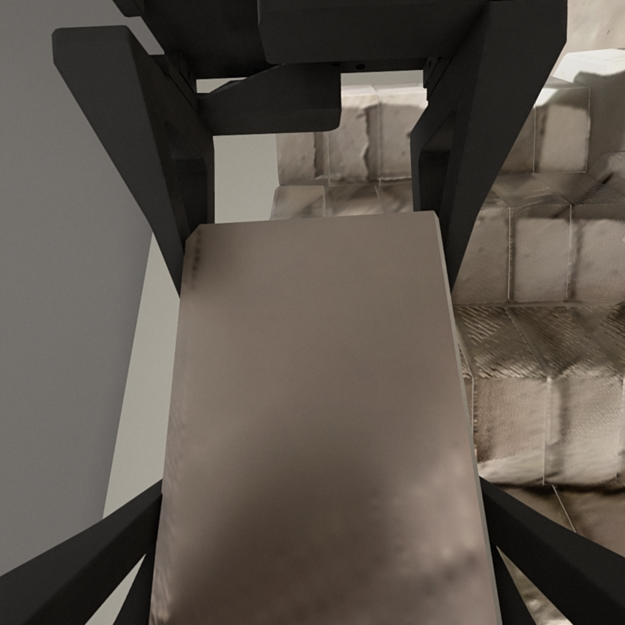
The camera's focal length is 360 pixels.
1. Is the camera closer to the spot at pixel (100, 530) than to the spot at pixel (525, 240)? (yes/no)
Yes.
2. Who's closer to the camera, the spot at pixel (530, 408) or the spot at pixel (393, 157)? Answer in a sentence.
Comparing the spot at pixel (530, 408) with the spot at pixel (393, 157), the nearer to the camera is the spot at pixel (530, 408).
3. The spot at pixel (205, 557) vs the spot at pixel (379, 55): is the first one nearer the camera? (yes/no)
Yes.
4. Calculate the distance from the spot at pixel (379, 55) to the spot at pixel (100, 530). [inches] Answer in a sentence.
The estimated distance from the spot at pixel (100, 530) to the spot at pixel (379, 55) is 5.1in.
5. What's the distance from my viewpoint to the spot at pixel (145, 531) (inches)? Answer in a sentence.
The distance from the camera to the spot at pixel (145, 531) is 3.0in.
